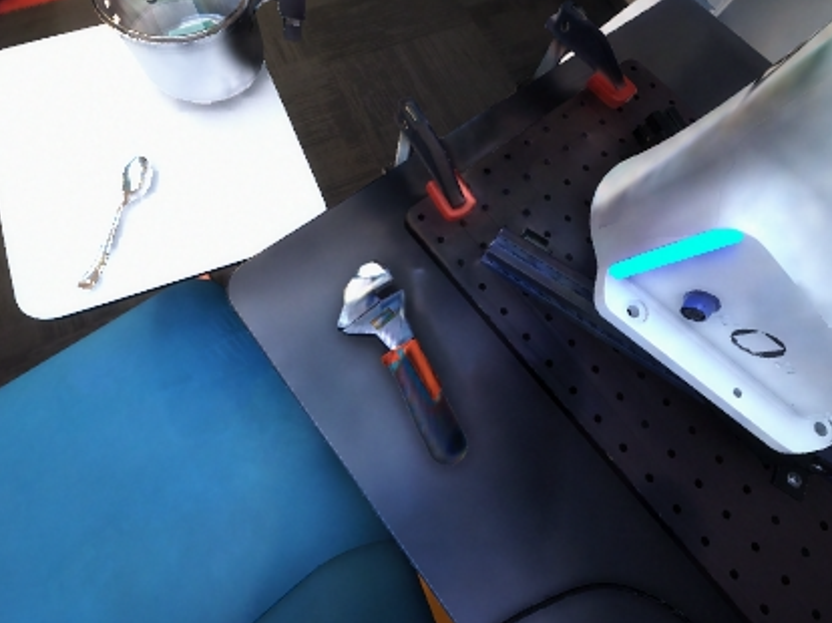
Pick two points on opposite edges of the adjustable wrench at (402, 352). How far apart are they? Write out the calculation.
Physical span ≈ 14.4 cm
Opposite edges: (349, 280), (468, 443)
Span in the image = √((468 − 349)² + (443 − 280)²) = 202 px
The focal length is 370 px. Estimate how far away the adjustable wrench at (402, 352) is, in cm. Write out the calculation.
Distance = focal length × physical span / span in the image = 370 × 14.4 / 202 = 26.4 cm
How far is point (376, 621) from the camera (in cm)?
35.4
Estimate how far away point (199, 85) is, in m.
0.453
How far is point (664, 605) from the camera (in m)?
0.245
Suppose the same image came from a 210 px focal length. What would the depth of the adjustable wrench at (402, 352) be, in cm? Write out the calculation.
Distance = focal length × physical span / span in the image = 210 × 14.4 / 202 = 15.0 cm
